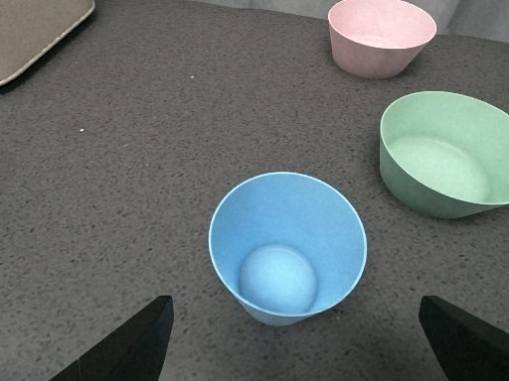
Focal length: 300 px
Q1. on the wrist cam picture how far up or down is the green bowl at (x=450, y=153) from where the fingers aim
Answer in inches.
A1. 0.9 up

Q2. how far sideways is the pink bowl at (x=384, y=26) from the tool tip
Answer in inches.
A2. 5.8 to the right

Q3. How far away from the fingertips is the blue cup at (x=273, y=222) (inches)? Number only.
A3. 3.7

Q4. To aim straight at the pink bowl at (x=384, y=26), how far up or down in the end effector's frame should the gripper travel (inches)?
A4. 6.2 up

Q5. How far vertically does the surface at (x=449, y=75) sit from the gripper's forward line, in the gripper's own frame (inches)?
A5. 3.8 up

Q6. How far does the arm still need to advance before the fingertips are even with the pink bowl at (x=384, y=26) (inches)? Number only.
A6. 12.9

Q7. I'm aiming for the green bowl at (x=450, y=153): left or right from here?
A7. right

